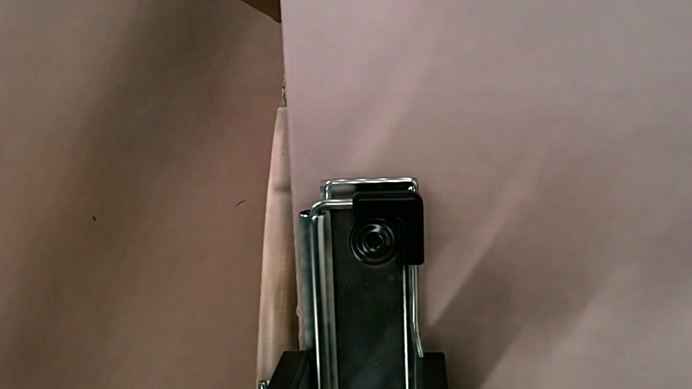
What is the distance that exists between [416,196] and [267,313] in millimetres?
91

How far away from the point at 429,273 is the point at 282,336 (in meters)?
0.078

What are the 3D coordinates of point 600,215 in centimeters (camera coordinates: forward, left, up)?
(14.9, -5.5, -0.5)

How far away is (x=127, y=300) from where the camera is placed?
0.551 metres

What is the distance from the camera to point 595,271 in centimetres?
15.1

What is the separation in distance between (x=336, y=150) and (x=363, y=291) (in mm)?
32

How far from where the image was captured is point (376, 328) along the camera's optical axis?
15.8cm

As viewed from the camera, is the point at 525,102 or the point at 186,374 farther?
the point at 186,374

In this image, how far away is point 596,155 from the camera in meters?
0.146

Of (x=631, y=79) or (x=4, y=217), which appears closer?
(x=631, y=79)

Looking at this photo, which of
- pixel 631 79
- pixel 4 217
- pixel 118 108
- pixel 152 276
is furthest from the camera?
pixel 4 217

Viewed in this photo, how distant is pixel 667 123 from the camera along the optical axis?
144 mm

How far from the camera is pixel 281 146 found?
0.737ft

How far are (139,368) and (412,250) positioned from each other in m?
0.438

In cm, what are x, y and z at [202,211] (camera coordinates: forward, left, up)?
(51.9, 10.6, -1.2)

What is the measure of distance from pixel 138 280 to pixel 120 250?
0.034 metres

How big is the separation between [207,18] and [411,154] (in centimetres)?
43.0

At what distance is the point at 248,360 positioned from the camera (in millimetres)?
476

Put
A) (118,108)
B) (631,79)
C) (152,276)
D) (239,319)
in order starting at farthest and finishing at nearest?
(118,108)
(152,276)
(239,319)
(631,79)

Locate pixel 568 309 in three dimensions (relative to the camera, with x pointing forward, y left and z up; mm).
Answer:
(153, -50, -26)

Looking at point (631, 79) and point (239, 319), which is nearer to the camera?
point (631, 79)

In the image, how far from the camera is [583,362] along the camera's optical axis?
6.13 inches

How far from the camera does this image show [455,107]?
0.481ft
